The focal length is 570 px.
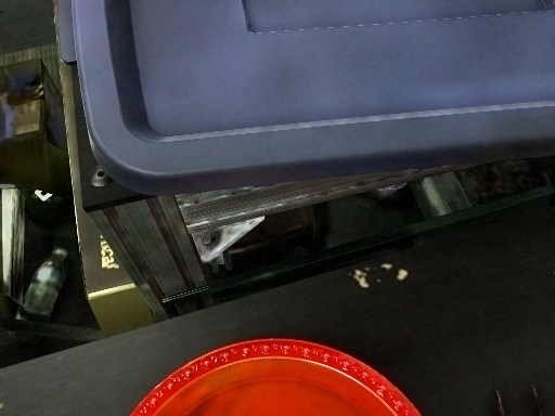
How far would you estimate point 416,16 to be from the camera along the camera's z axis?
0.331 meters

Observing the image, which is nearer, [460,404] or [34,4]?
[460,404]

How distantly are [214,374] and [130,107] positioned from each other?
0.460 feet

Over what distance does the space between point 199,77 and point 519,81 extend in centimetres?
17.5

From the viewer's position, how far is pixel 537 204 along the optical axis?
1.500ft

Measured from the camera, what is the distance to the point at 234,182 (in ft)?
0.875

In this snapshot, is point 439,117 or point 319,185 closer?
point 439,117

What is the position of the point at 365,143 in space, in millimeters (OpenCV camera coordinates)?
(42, -31, 269)

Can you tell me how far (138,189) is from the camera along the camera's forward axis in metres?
0.264

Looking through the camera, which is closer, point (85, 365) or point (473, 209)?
point (85, 365)

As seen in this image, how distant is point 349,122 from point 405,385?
0.532ft

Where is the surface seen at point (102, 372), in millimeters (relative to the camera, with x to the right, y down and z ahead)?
(-107, 101, 346)

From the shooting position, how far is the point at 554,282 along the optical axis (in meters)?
0.361

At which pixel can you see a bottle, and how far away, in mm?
[46, 274], 1146 mm

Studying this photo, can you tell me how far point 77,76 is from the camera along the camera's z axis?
0.368 metres

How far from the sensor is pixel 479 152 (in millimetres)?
283

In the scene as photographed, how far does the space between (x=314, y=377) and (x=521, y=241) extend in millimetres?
177

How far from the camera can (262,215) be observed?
0.372m
